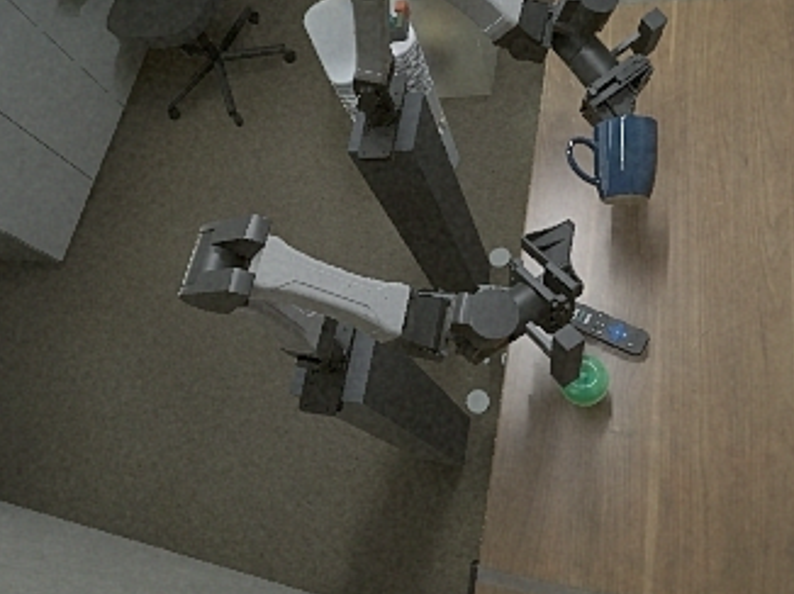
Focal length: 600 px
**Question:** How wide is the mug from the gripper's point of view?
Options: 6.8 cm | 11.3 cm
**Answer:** 11.3 cm

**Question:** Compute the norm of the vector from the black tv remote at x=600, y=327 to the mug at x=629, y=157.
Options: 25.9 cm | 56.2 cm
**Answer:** 25.9 cm

